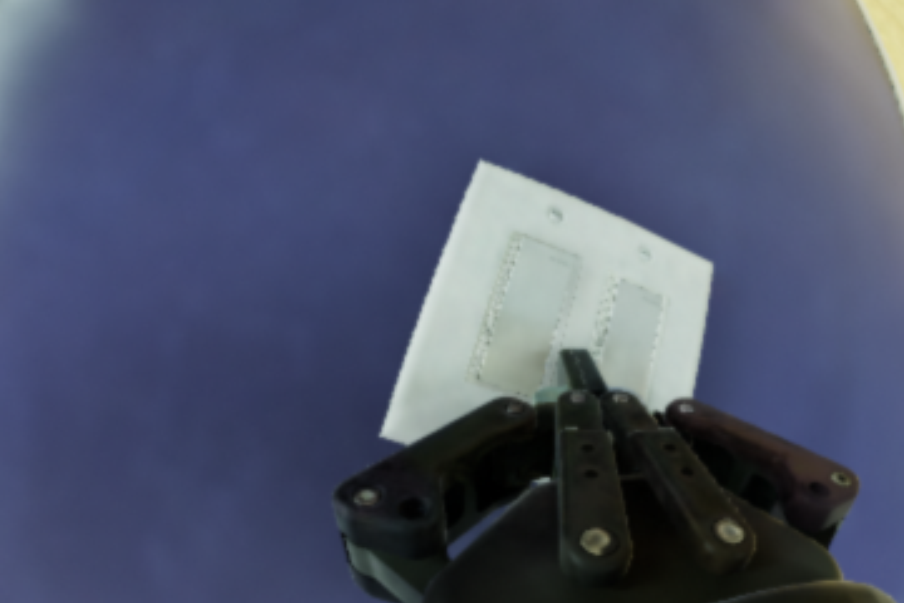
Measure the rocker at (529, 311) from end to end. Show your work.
Real span ≈ 6.1 cm
Edge pixels: (506, 389), (549, 247)
Span in pixels = √((549 − 506)² + (389 − 247)²) = 148 px
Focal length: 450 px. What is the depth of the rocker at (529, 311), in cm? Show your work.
Depth = focal length × real span ÷ span in pixels = 450 × 6.1 ÷ 148 = 18.5 cm
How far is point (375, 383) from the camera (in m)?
0.17
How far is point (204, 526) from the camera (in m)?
0.14
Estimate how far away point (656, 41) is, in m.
0.24
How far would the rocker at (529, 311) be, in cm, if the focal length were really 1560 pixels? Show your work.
Depth = focal length × real span ÷ span in pixels = 1560 × 6.1 ÷ 148 = 64.3 cm
